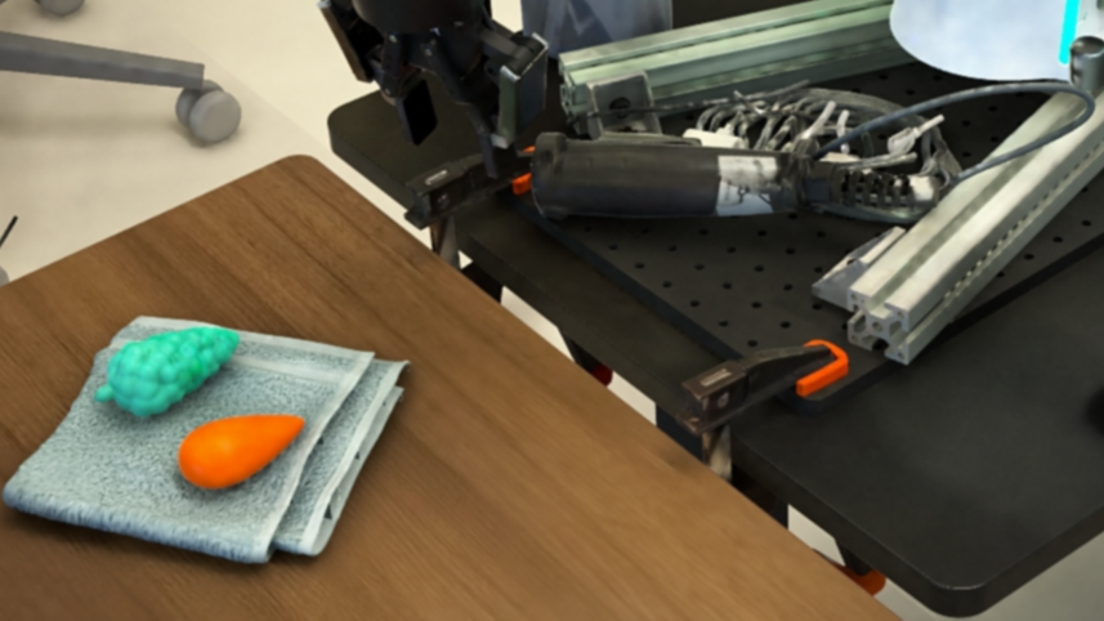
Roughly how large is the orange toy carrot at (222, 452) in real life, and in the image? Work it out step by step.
Actual size ≈ 6.7 cm
Endpoints: (179, 464), (297, 434)
Apparent size = √((297 - 179)² + (464 - 434)²) = 122 px
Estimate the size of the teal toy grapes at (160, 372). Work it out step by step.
Actual size ≈ 8.2 cm
Endpoints: (95, 392), (234, 351)
Apparent size = √((234 - 95)² + (392 - 351)²) = 145 px
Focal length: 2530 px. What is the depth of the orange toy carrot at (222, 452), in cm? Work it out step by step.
Distance from the camera = focal length · actual size / apparent size = 2530 · 6.7 / 122 = 138.9 cm
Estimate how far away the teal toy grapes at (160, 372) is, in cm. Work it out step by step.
Distance from the camera = focal length · actual size / apparent size = 2530 · 8.2 / 145 = 143.1 cm
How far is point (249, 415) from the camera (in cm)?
142.8
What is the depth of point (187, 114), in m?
2.918
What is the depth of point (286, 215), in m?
1.610
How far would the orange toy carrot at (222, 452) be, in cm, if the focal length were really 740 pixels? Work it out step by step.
Distance from the camera = focal length · actual size / apparent size = 740 · 6.7 / 122 = 40.6 cm
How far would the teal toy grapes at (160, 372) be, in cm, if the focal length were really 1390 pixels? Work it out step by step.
Distance from the camera = focal length · actual size / apparent size = 1390 · 8.2 / 145 = 78.6 cm
